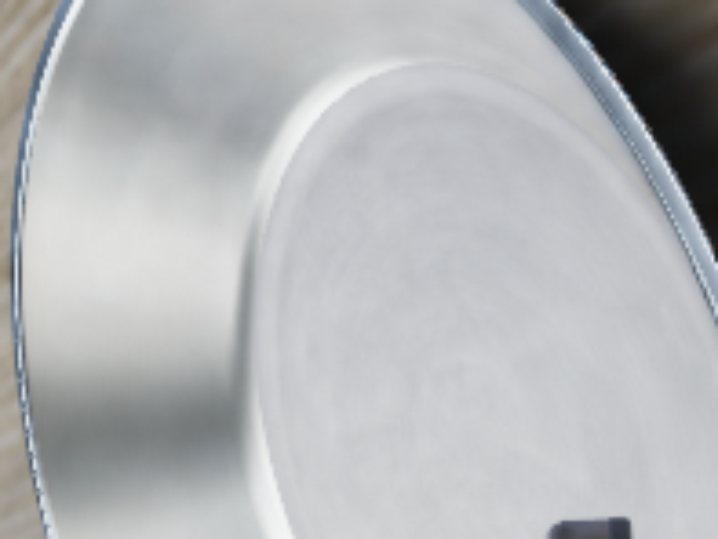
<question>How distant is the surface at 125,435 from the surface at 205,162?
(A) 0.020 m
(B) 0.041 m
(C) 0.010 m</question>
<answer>(B)</answer>
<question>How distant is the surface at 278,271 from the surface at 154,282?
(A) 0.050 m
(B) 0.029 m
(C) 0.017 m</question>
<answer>(C)</answer>
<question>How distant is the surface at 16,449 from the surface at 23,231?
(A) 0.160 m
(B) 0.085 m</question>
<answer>(B)</answer>
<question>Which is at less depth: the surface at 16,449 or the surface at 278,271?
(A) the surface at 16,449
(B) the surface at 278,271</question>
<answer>(B)</answer>
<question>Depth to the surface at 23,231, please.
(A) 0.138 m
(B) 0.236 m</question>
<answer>(B)</answer>
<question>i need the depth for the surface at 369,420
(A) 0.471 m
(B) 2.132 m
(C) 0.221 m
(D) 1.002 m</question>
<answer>(C)</answer>
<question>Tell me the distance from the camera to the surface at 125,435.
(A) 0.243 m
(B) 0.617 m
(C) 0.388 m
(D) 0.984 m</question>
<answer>(A)</answer>
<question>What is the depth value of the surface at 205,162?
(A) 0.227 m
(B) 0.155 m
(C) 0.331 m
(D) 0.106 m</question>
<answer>(A)</answer>
